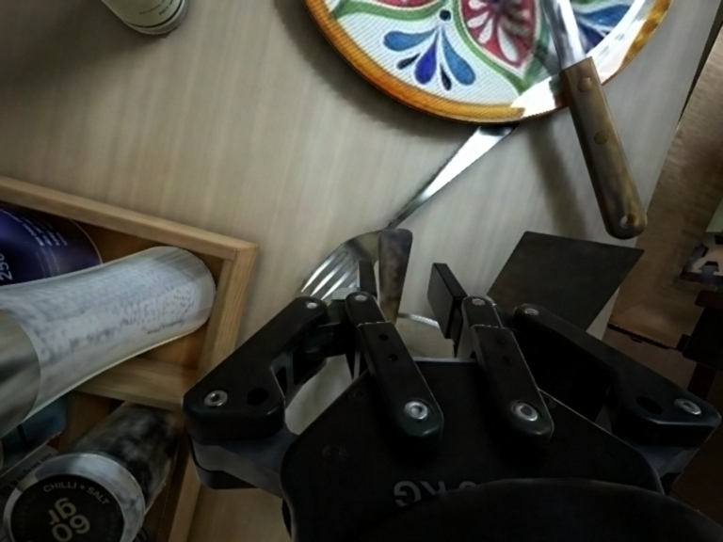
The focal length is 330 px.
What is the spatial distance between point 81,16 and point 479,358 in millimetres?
299

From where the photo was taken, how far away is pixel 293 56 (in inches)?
8.55

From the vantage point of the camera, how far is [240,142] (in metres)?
0.221

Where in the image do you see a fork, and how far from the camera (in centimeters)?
(482, 144), 22.7 centimeters

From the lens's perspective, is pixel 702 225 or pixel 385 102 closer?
pixel 385 102

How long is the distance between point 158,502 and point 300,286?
0.545 ft

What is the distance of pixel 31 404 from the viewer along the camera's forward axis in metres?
0.098

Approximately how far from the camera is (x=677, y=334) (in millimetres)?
333

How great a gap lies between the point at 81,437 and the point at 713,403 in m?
1.824

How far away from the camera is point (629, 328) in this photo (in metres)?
0.329

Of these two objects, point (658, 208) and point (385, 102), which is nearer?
point (385, 102)

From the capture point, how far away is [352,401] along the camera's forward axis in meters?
0.082

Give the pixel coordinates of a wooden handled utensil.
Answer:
(592, 119)

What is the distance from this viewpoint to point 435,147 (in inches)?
9.10

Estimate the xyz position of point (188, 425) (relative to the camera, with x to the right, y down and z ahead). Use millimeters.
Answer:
(-40, 36, 77)

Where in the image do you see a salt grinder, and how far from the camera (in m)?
(115,302), 0.137 m

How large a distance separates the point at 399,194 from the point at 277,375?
165 mm

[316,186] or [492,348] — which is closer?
[492,348]

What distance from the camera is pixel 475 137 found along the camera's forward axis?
22.6 cm

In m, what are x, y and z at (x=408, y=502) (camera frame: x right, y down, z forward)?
(0.009, 0.043, 0.062)
